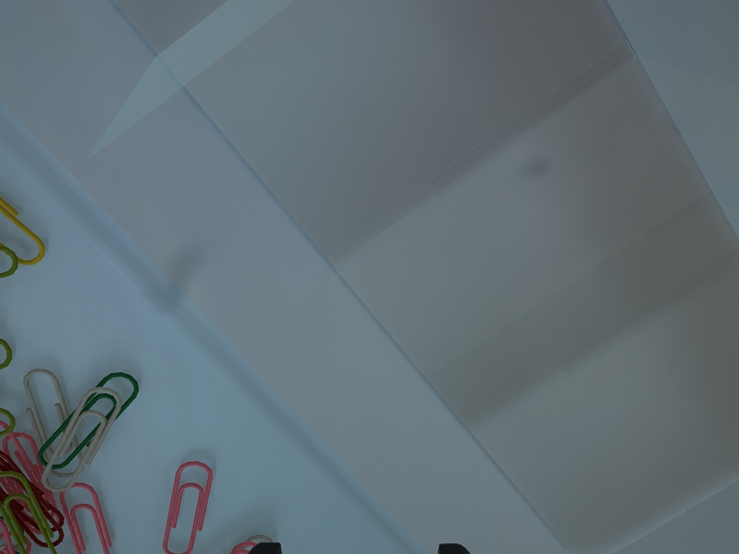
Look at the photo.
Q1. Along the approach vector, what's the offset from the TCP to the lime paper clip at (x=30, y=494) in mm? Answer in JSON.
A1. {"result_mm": 66}

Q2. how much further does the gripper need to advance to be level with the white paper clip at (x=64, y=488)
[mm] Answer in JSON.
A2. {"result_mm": 70}

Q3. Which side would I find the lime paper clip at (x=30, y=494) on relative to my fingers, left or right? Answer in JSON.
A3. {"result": "left"}

